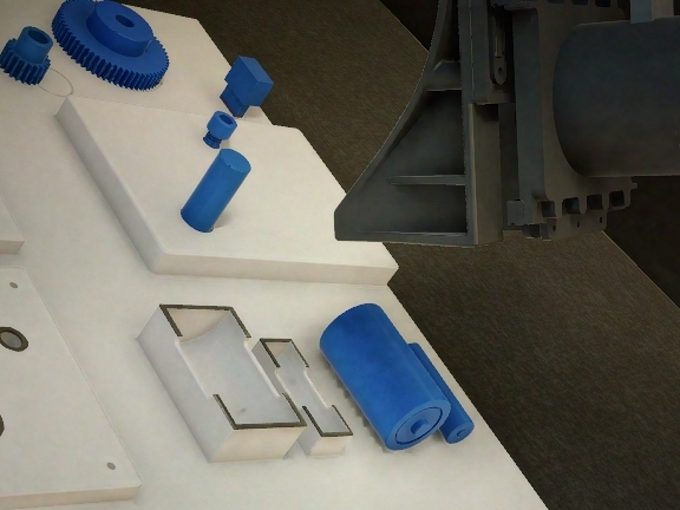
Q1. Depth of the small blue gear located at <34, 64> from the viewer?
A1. 28.7 inches.

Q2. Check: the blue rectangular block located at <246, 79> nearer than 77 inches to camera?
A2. Yes.

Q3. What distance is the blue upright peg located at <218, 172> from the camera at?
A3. 26.7 inches.

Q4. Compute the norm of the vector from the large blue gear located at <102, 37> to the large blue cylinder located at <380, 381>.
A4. 9.6 inches.

